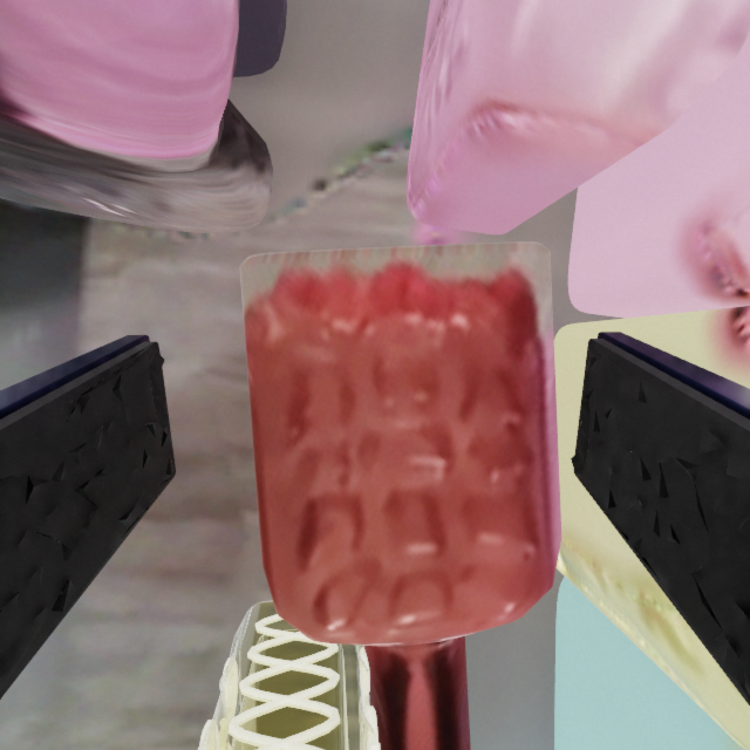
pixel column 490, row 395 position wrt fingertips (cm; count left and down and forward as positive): -2.2, +0.0, +0.6
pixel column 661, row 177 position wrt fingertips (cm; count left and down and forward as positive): -4.9, -3.9, +1.0
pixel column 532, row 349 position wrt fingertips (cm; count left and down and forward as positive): -3.0, -0.8, +0.9
